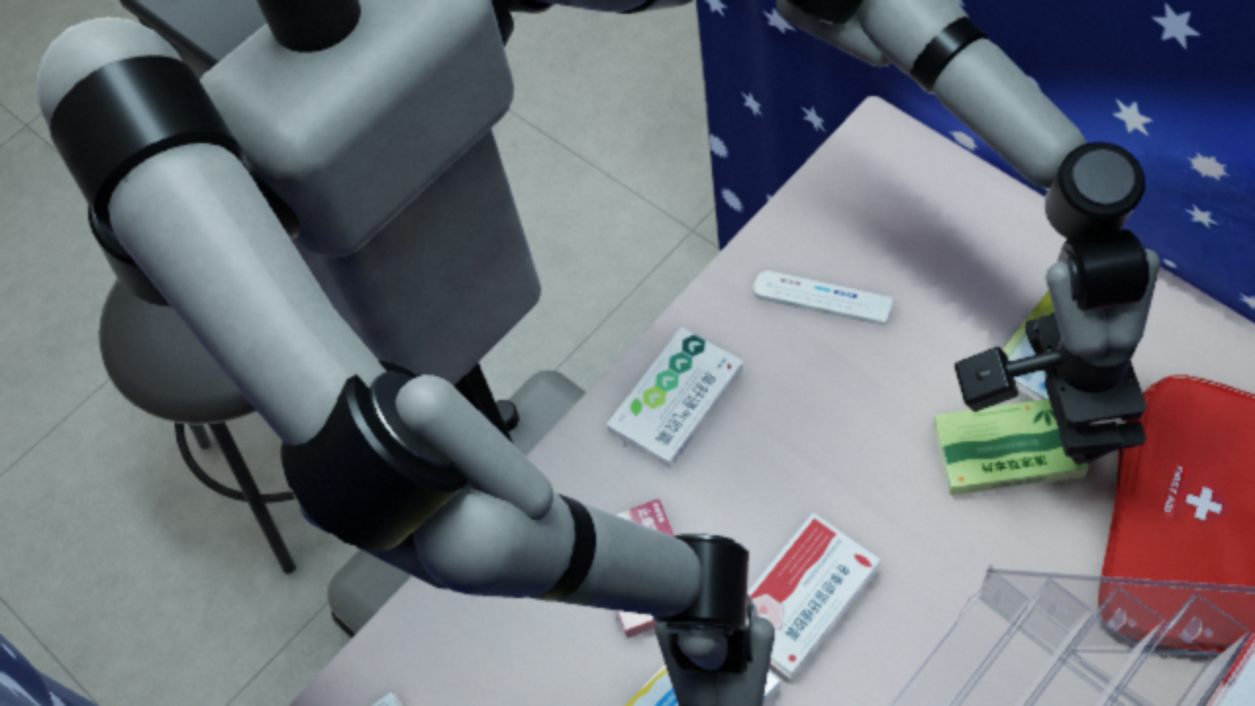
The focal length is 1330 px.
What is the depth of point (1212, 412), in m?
1.202
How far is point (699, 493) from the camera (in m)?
1.254
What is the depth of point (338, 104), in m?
0.837
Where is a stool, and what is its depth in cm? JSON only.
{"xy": [165, 365], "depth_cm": 172.5}
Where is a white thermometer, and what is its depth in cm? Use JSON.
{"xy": [869, 310], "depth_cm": 131.9}
